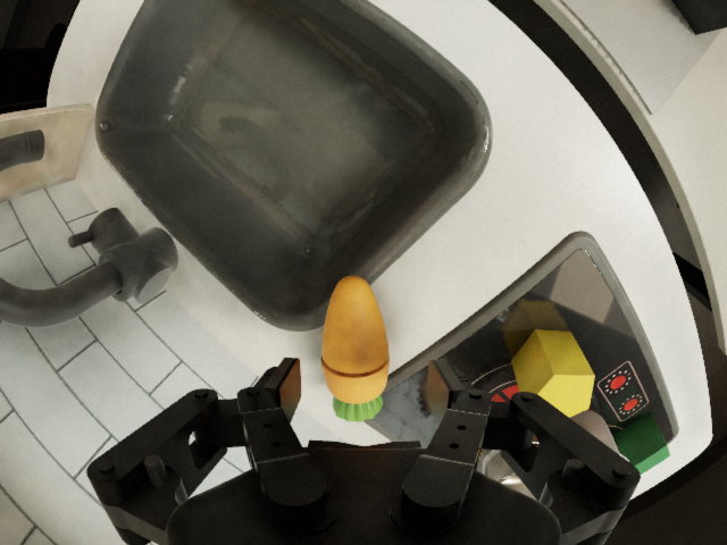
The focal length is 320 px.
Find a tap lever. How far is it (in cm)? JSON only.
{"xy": [76, 239], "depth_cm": 14.0}
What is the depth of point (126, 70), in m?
0.148
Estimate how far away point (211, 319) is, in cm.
21.2
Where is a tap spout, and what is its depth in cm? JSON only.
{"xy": [39, 315], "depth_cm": 9.7}
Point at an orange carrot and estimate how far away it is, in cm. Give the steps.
Location: (350, 338)
Endpoints: (354, 276), (354, 373)
Size in pixels = 373 - 276 = 97 px
Physical size ≈ 4.8 cm
Distance from the camera = focal length · physical size / size in pixels = 320 · 4.8 / 97 = 15.8 cm
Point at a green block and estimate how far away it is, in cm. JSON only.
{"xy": [644, 449], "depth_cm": 14.8}
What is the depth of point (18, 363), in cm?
9.5
